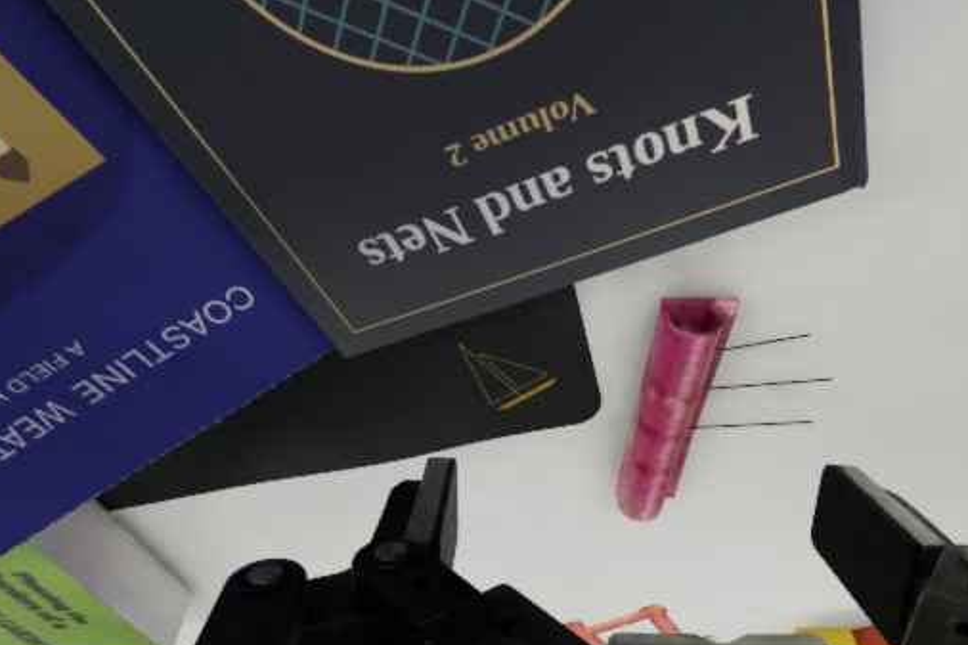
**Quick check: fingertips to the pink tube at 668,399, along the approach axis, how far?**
Around 15.3 cm forward.

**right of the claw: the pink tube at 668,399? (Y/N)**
Y

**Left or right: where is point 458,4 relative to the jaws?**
Going by the photo, left.

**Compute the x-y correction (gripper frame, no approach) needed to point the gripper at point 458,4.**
In the tool frame, pointing the fingers straight at point 458,4 calls for a shift of 4.3 cm left and 11.7 cm up.

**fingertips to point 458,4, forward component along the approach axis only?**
I'd say 5.1 cm.

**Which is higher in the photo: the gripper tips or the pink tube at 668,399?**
In the photo, the pink tube at 668,399 appears higher than the gripper tips.

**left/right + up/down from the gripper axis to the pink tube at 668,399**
It's 4.7 cm right and 3.6 cm down in the gripper's frame.

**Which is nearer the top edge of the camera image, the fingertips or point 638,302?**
Point 638,302 is nearer the top of the camera image than the fingertips.

